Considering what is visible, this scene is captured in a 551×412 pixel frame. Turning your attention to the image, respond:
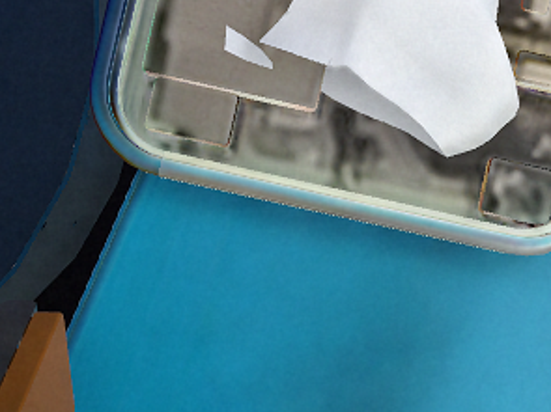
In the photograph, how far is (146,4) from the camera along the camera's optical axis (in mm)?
166

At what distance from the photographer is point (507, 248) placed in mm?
160

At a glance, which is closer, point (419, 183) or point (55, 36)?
point (419, 183)

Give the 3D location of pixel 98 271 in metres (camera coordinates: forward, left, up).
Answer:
(0.168, 0.025, -0.009)

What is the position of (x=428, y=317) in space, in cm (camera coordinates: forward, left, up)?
(16.8, -2.2, -1.6)

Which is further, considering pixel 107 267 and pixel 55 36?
pixel 55 36

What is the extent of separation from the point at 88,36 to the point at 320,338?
596 mm

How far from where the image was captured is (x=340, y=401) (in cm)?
16.8

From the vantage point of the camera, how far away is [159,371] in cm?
16.8

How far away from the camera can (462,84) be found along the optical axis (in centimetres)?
15.4

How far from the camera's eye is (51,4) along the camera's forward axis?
73.8 centimetres

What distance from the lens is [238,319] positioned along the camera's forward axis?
0.17 m

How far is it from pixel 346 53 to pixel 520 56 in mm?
28

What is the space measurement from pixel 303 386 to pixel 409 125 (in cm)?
4.0

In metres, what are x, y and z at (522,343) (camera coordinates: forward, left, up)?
(0.168, -0.036, -0.020)

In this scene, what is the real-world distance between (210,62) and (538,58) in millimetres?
46

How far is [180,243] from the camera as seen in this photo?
168mm

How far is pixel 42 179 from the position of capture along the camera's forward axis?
2.422 ft

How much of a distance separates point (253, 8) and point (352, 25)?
1.7 centimetres
